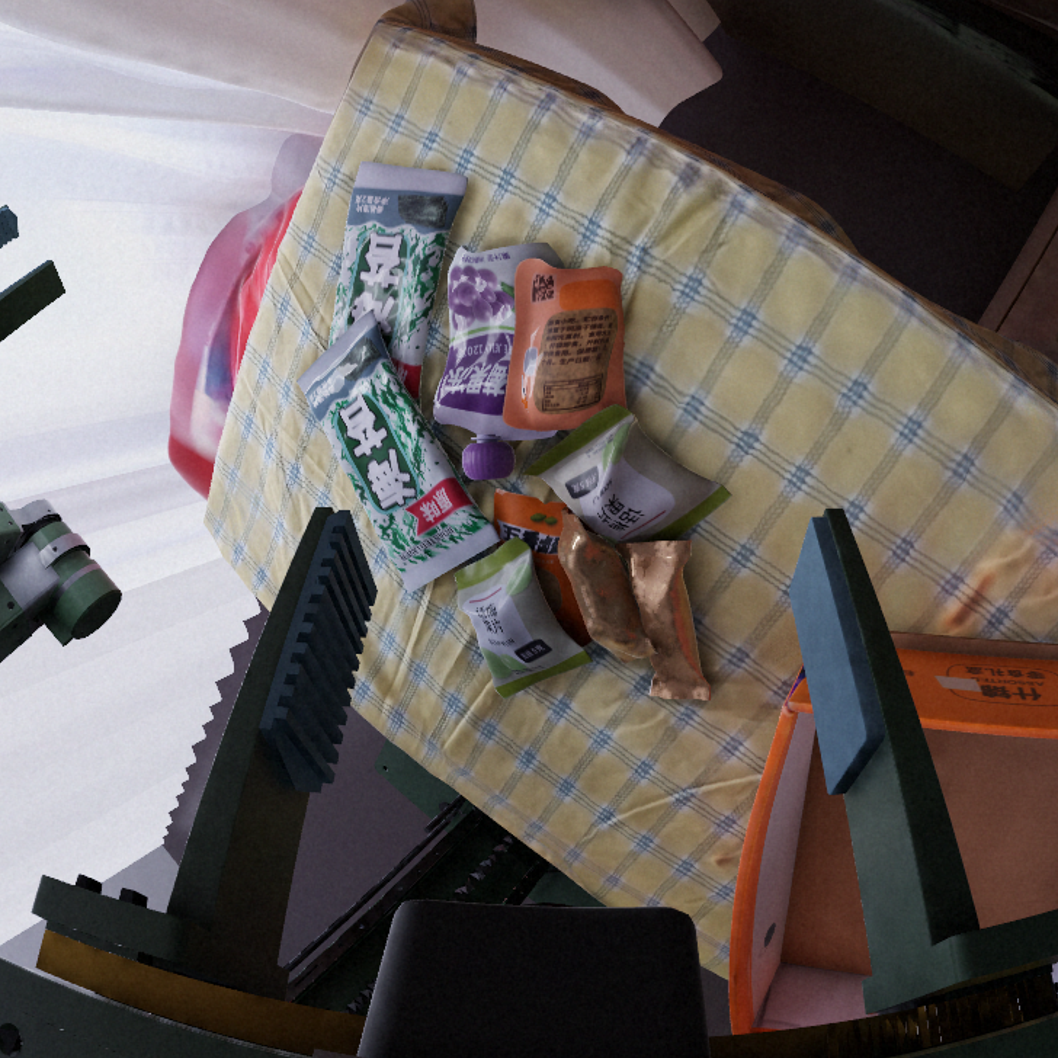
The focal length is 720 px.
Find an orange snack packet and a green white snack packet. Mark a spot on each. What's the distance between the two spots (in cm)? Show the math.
Orange snack packet: pixel (563, 380), depth ≈ 33.7 cm
Green white snack packet: pixel (619, 452), depth ≈ 33.3 cm
Gap across the image ≈ 4.4 cm
Depth gap = 33.7 - 33.3 = 0.4 cm
Distance = √(gap across the image² + depth gap²) = √(4.4² + 0.4²) = 4.4 cm
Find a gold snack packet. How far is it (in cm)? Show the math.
Pixel: (621, 622)
Edge pixels: (574, 595), (626, 574)
Apparent size = √((626 - 574)² + (595 - 574)²) = 56 px
Real size ≈ 2.8 cm
Distance = focal length · real size / apparent size = 720 · 2.8 / 56 = 36.0 cm
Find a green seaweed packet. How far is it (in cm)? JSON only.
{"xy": [412, 217], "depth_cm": 37.1}
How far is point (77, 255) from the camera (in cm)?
49.2
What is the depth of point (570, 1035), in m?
0.036
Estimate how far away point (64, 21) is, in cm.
23.5
